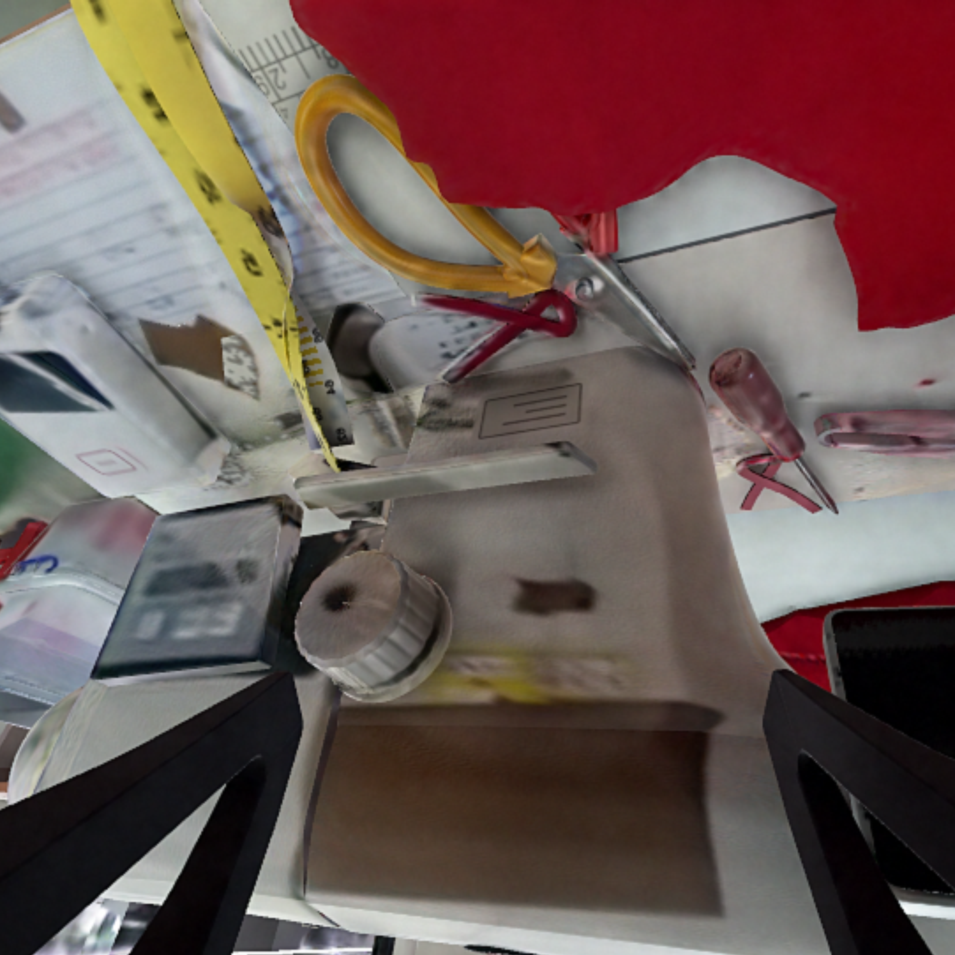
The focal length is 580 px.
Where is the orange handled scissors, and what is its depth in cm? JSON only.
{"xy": [325, 97], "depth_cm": 17.2}
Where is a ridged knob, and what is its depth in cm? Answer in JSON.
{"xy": [389, 622], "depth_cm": 17.5}
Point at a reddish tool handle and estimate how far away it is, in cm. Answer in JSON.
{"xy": [752, 383], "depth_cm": 23.6}
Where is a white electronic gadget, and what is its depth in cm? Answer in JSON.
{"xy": [46, 345], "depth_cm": 23.5}
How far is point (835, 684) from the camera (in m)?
0.150
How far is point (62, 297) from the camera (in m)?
0.238
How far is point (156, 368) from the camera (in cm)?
28.1
